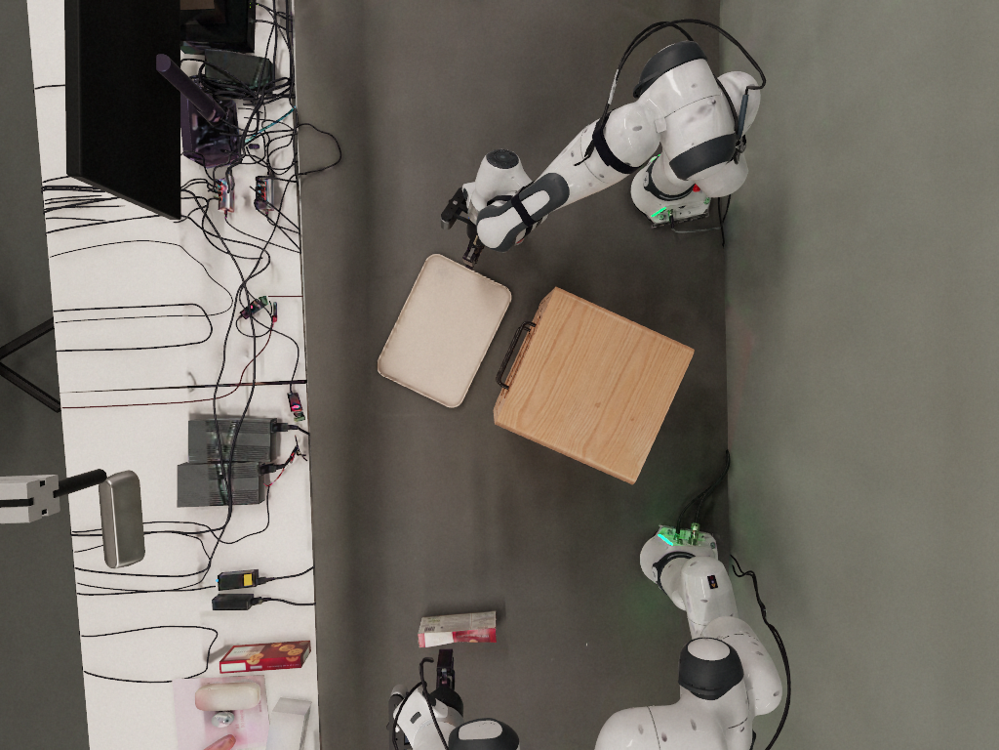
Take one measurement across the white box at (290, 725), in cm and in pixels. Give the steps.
True size ~ 10.5 cm
Edges: (270, 722), (307, 728)
Size in the image = sqrt((307 - 270)**2 + (728 - 722)**2) = 37 px
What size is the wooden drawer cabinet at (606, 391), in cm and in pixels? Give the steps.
True size ~ 39.0 cm
Edges: (508, 347), (664, 418)
Size in the image = sqrt((664 - 508)**2 + (418 - 347)**2) = 171 px
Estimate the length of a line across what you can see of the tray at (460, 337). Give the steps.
True size ~ 26.6 cm
Edges: (402, 310), (486, 351)
Size in the image = sqrt((486 - 402)**2 + (351 - 310)**2) = 93 px
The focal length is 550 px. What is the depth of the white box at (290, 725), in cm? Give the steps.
Distance = focal length * true size / size in the image = 550 * 10.5 / 37 = 156.1 cm
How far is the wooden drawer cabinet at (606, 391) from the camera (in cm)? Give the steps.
Distance = focal length * true size / size in the image = 550 * 39.0 / 171 = 125.4 cm
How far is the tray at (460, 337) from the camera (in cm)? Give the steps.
Distance = focal length * true size / size in the image = 550 * 26.6 / 93 = 157.3 cm
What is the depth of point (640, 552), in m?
1.599
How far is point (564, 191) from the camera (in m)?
0.997
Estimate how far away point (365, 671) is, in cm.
159.1
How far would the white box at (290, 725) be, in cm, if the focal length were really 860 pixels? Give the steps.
Distance = focal length * true size / size in the image = 860 * 10.5 / 37 = 244.1 cm
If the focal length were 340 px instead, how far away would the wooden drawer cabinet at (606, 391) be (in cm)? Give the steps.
Distance = focal length * true size / size in the image = 340 * 39.0 / 171 = 77.5 cm
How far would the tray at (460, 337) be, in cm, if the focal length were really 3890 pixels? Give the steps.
Distance = focal length * true size / size in the image = 3890 * 26.6 / 93 = 1112.6 cm
